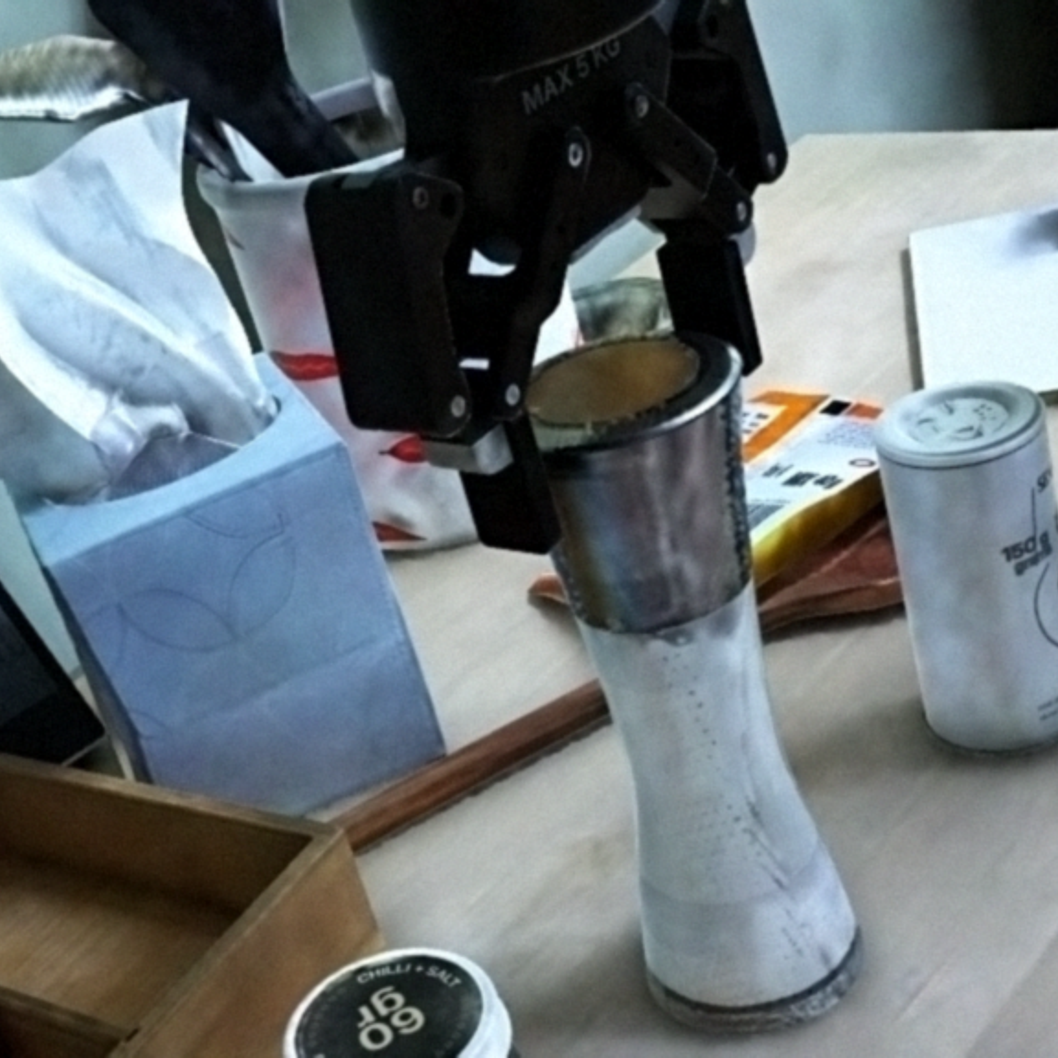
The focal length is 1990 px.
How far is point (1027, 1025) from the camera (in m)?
0.53
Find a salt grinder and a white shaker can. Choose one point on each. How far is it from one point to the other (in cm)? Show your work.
Salt grinder: at (768, 952), depth ≈ 54.5 cm
White shaker can: at (956, 491), depth ≈ 58.5 cm
Gap in the image plane ≈ 14.3 cm
Depth gap = 58.5 - 54.5 = 4.0 cm
Straight-line distance = √(gap in the image plane² + depth gap²) = √(14.3² + 4.0²) = 14.8 cm
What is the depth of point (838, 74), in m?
1.22
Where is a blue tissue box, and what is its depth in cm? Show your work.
Position in the image: (243, 638)
Edges: (164, 439), (317, 809)
Size in the image = √((317 - 164)² + (809 - 439)²) = 400 px
Real size ≈ 14.3 cm
Depth = focal length · real size / size in the image = 1990 · 14.3 / 400 = 71.1 cm
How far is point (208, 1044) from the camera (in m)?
0.57
